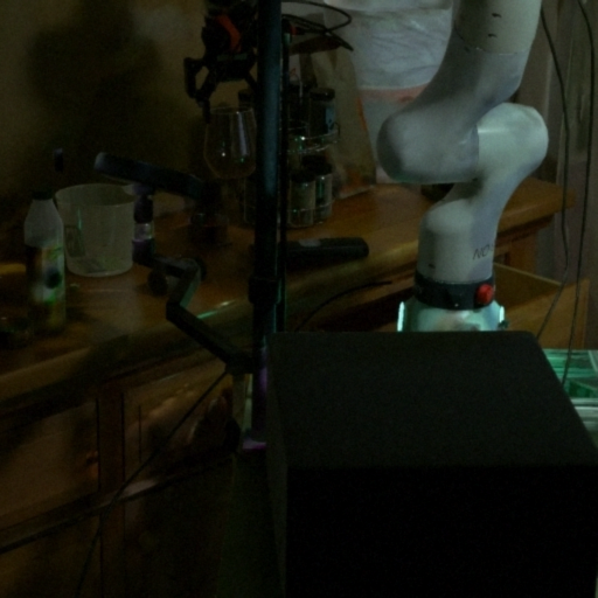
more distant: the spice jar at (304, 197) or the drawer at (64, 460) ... the spice jar
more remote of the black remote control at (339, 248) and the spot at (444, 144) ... the black remote control at (339, 248)
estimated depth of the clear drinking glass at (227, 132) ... 9 feet
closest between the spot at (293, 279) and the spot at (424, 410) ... the spot at (424, 410)
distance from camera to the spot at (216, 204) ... 10 feet
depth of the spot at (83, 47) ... 9 feet
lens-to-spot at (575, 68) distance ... 12 feet
